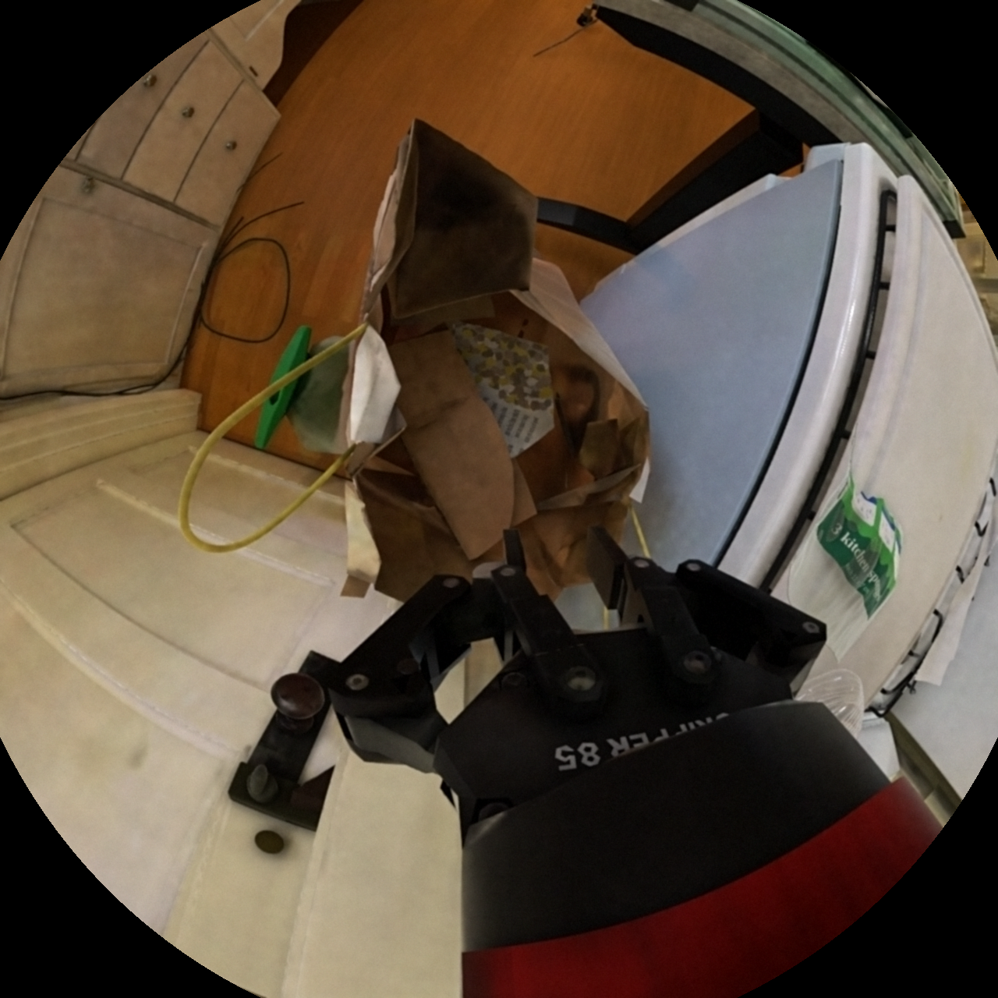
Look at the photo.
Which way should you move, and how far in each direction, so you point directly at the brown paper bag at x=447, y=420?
About 5.8 centimeters left and 3.9 centimeters up.
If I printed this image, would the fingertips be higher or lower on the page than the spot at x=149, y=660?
The fingertips are higher in the image.
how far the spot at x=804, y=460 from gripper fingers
About 16.2 centimeters straight-line.
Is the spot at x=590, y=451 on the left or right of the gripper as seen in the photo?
I'd say right.
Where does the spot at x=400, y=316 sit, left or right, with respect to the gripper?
That's left.
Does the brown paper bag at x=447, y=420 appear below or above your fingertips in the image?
In the image, the brown paper bag at x=447, y=420 is above the fingertips.
